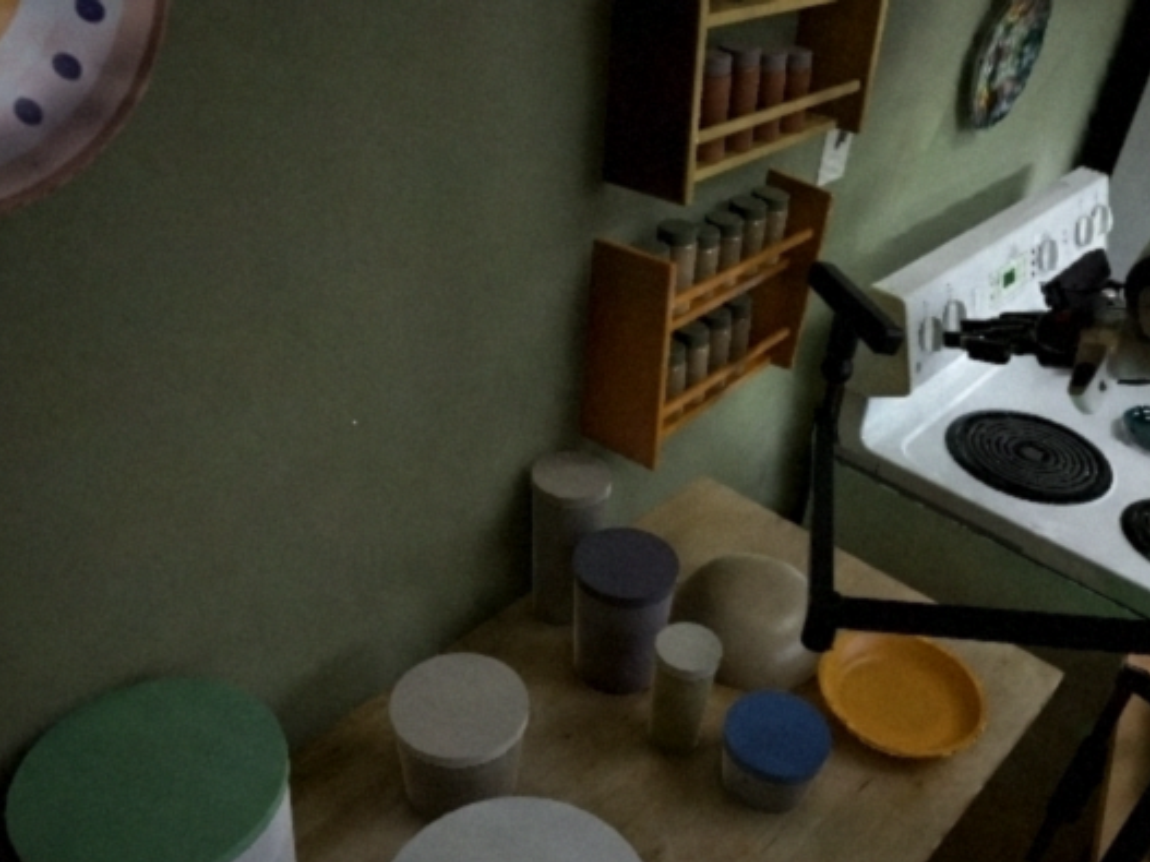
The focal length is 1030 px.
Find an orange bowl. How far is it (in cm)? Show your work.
Pixel: (887, 690)
Opposite edges: (818, 688), (986, 702)
Size in pixels = √((986 - 818)² + (702 - 688)²) = 169 px
Physical size ≈ 18.1 cm
Distance = focal length · physical size / size in pixels = 1030 · 18.1 / 169 = 110.3 cm
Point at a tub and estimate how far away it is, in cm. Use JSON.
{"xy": [212, 843], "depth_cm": 69.3}
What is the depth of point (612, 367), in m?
1.05
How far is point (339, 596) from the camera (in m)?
0.94
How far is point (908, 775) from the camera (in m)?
1.05
